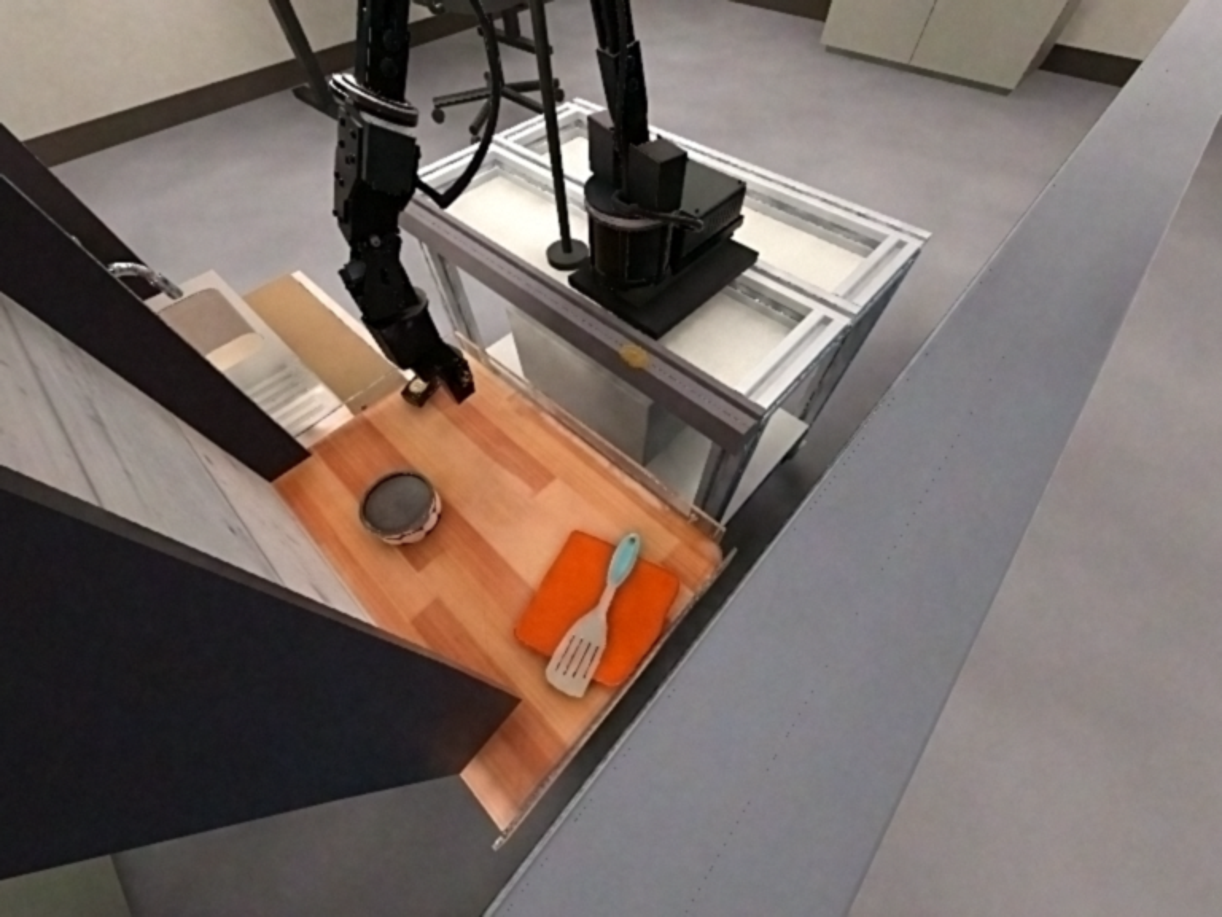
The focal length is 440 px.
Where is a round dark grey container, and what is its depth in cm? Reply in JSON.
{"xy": [409, 510], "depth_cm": 40.2}
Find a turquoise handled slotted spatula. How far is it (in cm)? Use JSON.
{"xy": [597, 632], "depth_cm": 35.7}
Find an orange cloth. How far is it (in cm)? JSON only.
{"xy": [576, 596], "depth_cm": 37.7}
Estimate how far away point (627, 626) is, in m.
0.36
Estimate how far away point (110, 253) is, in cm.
59.6
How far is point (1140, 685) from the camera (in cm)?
80.3
